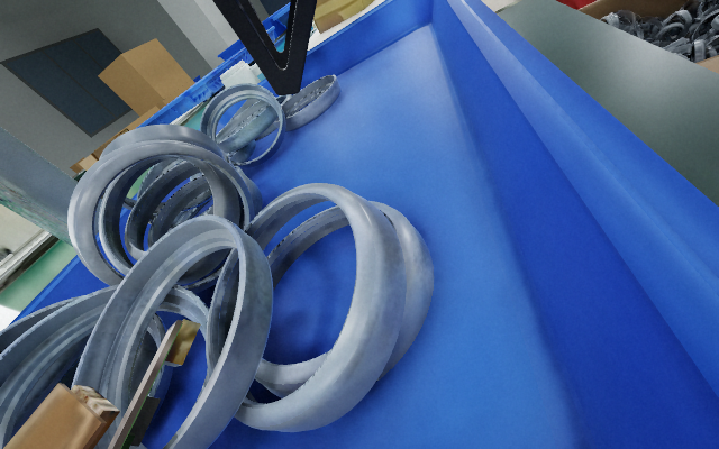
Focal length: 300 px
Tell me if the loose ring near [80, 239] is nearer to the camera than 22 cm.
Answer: Yep.
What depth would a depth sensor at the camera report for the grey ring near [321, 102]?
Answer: 21.0 cm.
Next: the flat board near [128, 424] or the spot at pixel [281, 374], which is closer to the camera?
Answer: The flat board near [128, 424].
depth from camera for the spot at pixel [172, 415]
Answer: 9.0 cm.
